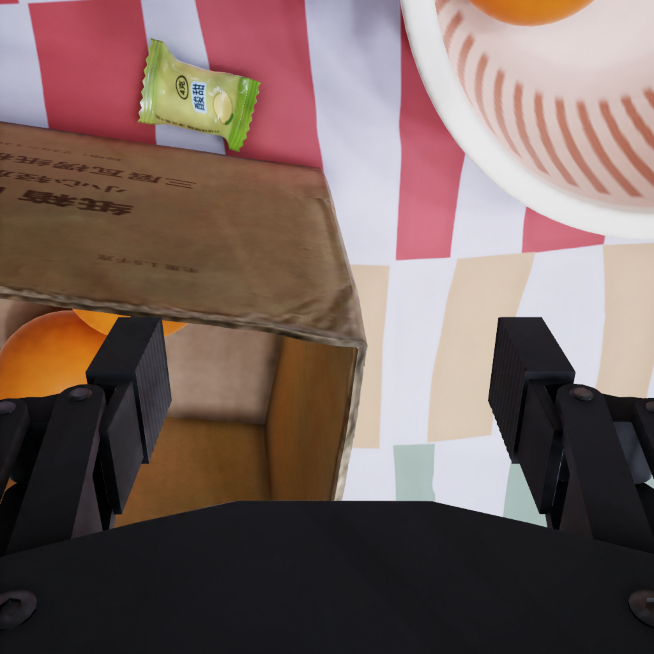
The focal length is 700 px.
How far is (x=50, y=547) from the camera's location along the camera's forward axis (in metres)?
0.072

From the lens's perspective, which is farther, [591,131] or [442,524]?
[591,131]

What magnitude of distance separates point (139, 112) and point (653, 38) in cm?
21.0

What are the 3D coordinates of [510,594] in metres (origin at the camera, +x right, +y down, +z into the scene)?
(0.018, 0.026, 0.067)

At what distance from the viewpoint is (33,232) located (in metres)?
0.185

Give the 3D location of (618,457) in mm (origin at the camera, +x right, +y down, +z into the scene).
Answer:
(38, 17, 90)

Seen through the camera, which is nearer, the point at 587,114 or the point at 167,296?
the point at 167,296

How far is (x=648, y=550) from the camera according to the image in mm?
75

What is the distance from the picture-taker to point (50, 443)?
93 mm

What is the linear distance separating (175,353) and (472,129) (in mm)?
185

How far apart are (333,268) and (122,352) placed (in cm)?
10.0

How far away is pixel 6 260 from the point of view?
16.9 cm

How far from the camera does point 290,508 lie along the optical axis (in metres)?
0.077

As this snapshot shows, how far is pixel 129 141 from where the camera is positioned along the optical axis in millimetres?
287

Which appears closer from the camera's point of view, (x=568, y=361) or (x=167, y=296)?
(x=568, y=361)

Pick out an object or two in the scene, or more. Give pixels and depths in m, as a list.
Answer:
- small lime candy packet (198, 106): 0.271 m

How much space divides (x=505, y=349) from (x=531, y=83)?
0.649 ft

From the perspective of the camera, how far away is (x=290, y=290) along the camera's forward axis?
7.32 inches
